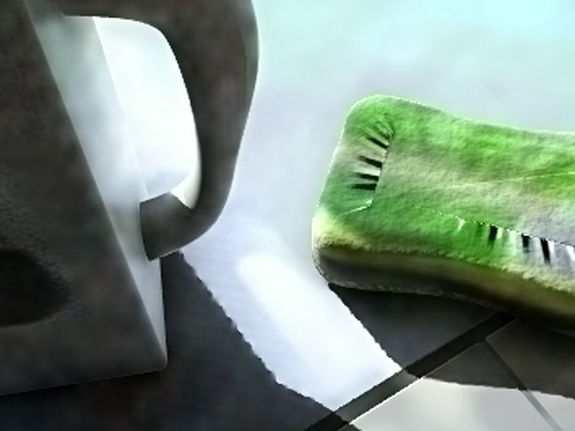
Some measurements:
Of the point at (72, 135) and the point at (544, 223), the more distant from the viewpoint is the point at (544, 223).
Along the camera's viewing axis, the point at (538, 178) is 29.8 cm out.
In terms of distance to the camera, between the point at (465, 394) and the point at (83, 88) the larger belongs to the point at (465, 394).
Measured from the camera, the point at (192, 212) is 26.2 cm away.
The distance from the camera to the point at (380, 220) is 28.9 cm.
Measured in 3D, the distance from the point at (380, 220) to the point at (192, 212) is 7.0 cm.
